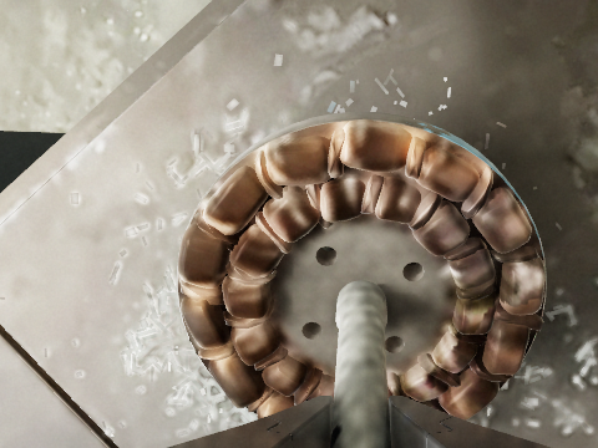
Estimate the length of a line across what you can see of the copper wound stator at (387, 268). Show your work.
Physical size: about 13.2 cm
Edges: (189, 340), (531, 217)
Size in pixels = sqrt((531 - 189)^2 + (340 - 217)^2) = 363 px
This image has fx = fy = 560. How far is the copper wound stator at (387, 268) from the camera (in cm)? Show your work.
Distance = focal length * physical size / size in pixels = 560 * 13.2 / 363 = 20.4 cm
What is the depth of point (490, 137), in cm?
25.2
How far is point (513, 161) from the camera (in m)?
0.253
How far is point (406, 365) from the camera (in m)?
0.221
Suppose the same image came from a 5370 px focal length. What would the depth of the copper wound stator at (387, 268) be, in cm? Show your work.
Distance = focal length * physical size / size in pixels = 5370 * 13.2 / 363 = 195.3 cm
